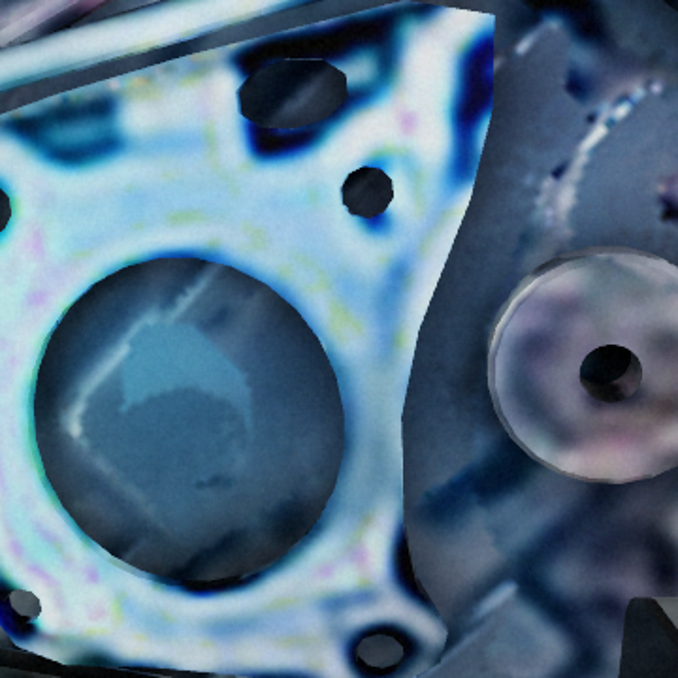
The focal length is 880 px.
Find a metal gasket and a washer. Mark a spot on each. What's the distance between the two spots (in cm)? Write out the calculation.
Metal gasket: pixel (185, 191), depth ≈ 12.0 cm
Washer: pixel (530, 328), depth ≈ 11.7 cm
Difference across the image ≈ 5.0 cm
Depth difference = 12.0 - 11.7 = 0.3 cm
Distance = √(difference across the image² + depth difference²) = √(5.0² + 0.3²) = 5.0 cm
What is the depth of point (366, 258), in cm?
11.7
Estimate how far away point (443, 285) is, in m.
0.127
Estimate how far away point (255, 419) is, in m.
0.138
